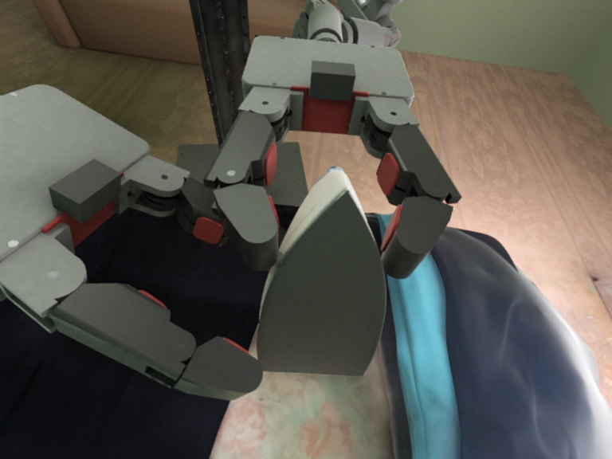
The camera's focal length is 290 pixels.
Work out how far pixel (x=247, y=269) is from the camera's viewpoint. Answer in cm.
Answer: 40.5
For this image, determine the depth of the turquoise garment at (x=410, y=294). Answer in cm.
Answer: 34.3
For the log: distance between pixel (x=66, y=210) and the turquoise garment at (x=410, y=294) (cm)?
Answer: 34.1
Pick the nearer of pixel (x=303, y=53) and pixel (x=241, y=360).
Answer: pixel (x=241, y=360)
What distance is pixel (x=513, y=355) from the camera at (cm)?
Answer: 31.7
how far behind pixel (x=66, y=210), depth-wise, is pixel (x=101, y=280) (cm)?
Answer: 16.8
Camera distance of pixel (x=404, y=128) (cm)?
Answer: 25.7
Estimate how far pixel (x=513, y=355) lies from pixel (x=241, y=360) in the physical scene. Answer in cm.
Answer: 30.0
